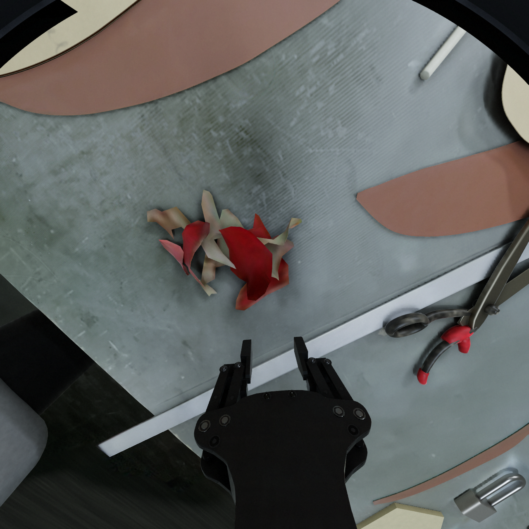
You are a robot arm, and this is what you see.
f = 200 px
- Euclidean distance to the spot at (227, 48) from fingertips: 24 centimetres
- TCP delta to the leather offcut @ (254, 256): 2 centimetres to the left / 7 centimetres up / 3 centimetres forward
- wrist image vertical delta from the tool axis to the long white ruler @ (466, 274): 5 centimetres up
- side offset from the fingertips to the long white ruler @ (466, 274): 21 centimetres to the right
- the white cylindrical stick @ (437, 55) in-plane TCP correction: 13 centimetres to the right / 23 centimetres up
